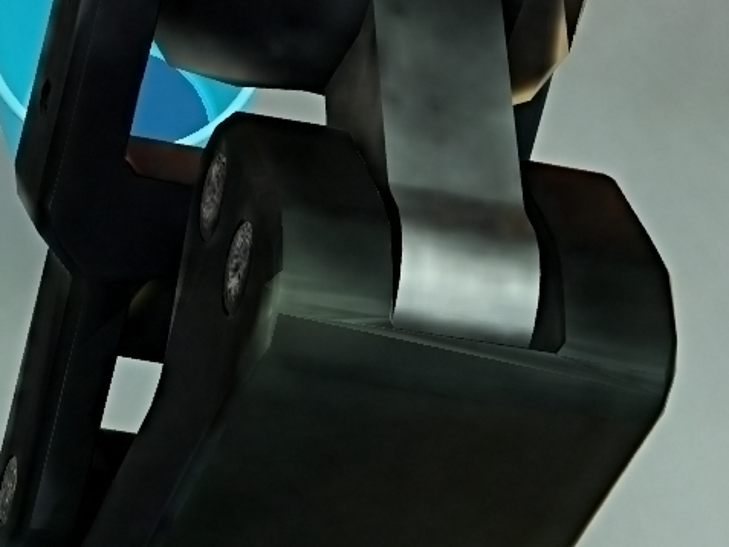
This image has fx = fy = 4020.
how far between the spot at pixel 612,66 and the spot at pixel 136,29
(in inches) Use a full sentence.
The 3D distance between the spot at pixel 612,66 and the spot at pixel 136,29 comes to 13.8 inches.
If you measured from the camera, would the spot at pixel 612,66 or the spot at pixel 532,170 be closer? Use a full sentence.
Looking at the spot at pixel 612,66 and the spot at pixel 532,170, the camera sits closer to the spot at pixel 532,170.
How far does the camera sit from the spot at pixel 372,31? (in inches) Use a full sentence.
The spot at pixel 372,31 lies at roughly 10.1 inches from the camera.
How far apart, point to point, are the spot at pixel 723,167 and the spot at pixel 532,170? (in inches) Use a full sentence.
The distance from the spot at pixel 723,167 to the spot at pixel 532,170 is 14.4 inches.
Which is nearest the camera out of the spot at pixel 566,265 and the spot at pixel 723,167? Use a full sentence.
Looking at the spot at pixel 566,265 and the spot at pixel 723,167, what sits nearer the lens is the spot at pixel 566,265.
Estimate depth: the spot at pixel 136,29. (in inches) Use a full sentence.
The distance from the camera to the spot at pixel 136,29 is 11.0 inches.
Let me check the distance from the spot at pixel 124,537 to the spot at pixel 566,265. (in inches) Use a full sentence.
As the crow flies, the spot at pixel 124,537 to the spot at pixel 566,265 is 1.4 inches.
